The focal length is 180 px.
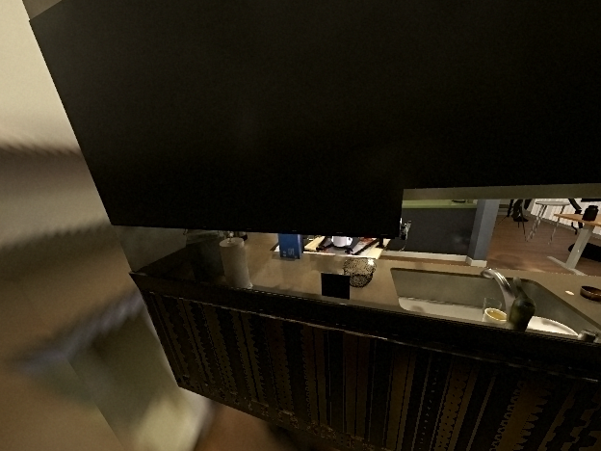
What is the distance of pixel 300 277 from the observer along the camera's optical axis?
1173mm

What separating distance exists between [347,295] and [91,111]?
55.70 inches

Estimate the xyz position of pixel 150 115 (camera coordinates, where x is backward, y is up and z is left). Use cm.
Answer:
(-74.6, 45.6, 61.8)

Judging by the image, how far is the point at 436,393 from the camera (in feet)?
2.514

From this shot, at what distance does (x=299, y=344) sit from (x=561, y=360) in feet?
3.062

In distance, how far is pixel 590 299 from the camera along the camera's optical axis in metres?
0.825

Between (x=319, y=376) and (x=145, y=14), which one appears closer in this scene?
(x=145, y=14)

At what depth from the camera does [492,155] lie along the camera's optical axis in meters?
0.472

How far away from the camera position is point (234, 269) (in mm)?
1001

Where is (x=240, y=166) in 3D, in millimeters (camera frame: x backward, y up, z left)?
(-697, 230, 232)

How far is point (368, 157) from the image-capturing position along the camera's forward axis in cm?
55.7

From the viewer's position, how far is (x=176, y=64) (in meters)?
0.644

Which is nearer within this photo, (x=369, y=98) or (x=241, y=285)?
(x=369, y=98)

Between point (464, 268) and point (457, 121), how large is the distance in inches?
41.41

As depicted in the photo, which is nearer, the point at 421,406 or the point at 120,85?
the point at 120,85

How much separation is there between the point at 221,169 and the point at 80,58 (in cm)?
77.4

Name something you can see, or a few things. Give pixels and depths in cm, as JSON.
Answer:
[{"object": "paper towel roll", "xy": [233, 274], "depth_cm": 100.8}, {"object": "small brown container", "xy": [596, 293], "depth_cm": 84.1}]

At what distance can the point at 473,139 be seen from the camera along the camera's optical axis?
47.3cm
